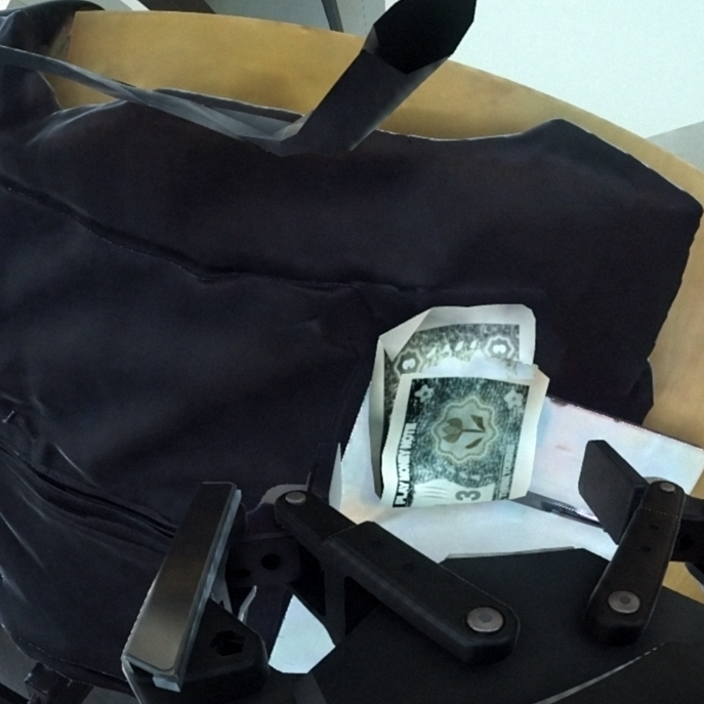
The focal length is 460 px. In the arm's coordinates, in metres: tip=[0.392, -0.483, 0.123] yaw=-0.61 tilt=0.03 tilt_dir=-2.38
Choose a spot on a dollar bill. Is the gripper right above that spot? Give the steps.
Dollar bill: pixel (478, 413)
Spot straight below the gripper: (453, 421)
Offset right in the image ≈ 0.011 m
Offset up in the image ≈ 0.004 m
Image right, in the arm's axes = (cos(yaw), sin(yaw)) = (cos(-0.61), sin(-0.61)) = (0.820, -0.573)
Image up, in the arm's axes = (-sin(yaw), cos(yaw)) = (0.573, 0.820)
Move = offset right × image right + offset up × image up = 0.011 × (0.820, -0.573) + 0.004 × (0.573, 0.820) = (0.011, -0.003) m
Target = tip + move = (0.392, -0.483) + (0.011, -0.003) = (0.403, -0.486) m
Length of the move = √(0.011² + (-0.003)²) = 0.011 m
Lined up (within 0.02 m)? 0.011 < 0.02, so yes
